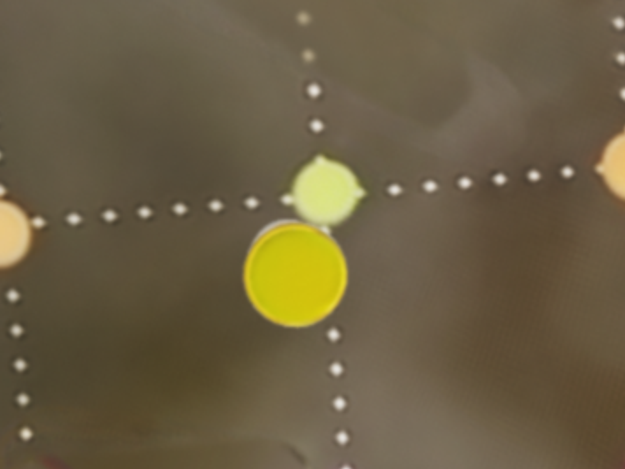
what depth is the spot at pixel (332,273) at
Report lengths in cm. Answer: 18.8
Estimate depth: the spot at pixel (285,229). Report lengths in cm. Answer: 18.7
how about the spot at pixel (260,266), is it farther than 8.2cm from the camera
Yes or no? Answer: Yes.
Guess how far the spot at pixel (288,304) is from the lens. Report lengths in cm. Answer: 18.7
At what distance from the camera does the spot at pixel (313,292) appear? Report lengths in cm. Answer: 18.8
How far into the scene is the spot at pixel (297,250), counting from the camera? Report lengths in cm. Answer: 18.7
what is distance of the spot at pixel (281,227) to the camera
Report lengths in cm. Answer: 18.8
